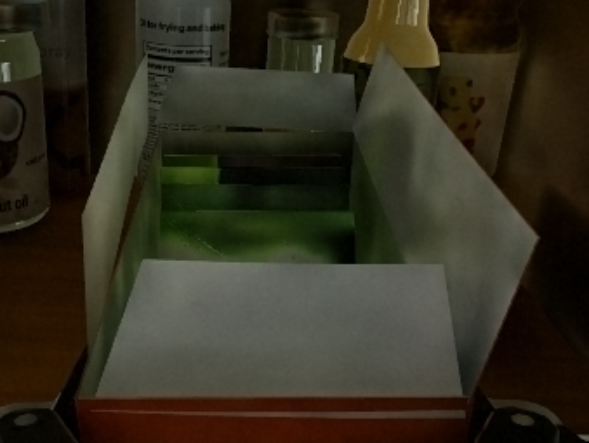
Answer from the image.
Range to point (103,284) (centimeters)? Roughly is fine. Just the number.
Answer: 13
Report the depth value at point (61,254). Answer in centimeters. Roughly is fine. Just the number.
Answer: 38
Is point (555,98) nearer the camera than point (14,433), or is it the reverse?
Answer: point (14,433)
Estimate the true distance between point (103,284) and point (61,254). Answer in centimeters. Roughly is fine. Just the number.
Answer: 27
